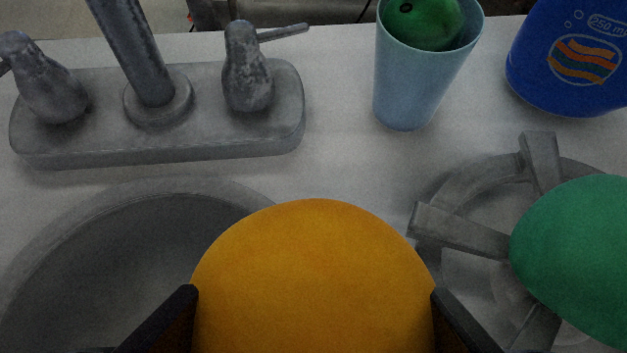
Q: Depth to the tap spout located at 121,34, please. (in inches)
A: 7.1 in
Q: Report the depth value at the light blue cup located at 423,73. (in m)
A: 0.196 m
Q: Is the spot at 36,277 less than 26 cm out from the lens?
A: yes
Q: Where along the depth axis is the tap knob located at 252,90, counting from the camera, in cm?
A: 21.2 cm
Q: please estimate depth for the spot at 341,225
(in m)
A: 0.092 m
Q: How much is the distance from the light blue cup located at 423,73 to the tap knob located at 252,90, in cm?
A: 8.2 cm
